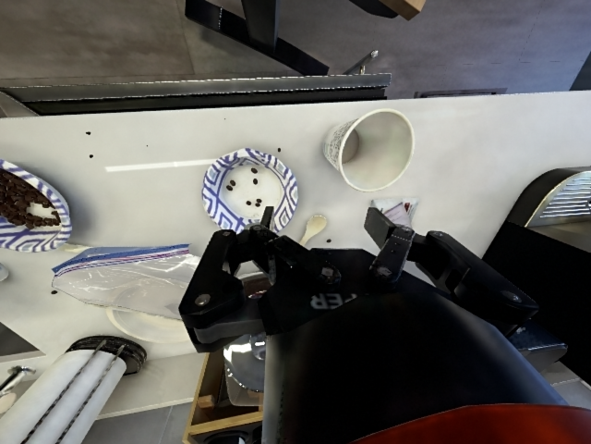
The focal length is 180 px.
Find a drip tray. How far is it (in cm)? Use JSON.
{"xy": [559, 191], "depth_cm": 35.4}
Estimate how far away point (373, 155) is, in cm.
25.9
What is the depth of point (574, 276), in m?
0.331
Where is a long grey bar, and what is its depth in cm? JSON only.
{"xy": [45, 94], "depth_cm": 25.9}
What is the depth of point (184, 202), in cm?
30.6
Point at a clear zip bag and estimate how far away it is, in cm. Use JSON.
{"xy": [146, 272], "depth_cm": 29.8}
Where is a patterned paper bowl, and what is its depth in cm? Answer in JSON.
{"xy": [225, 213], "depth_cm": 30.6}
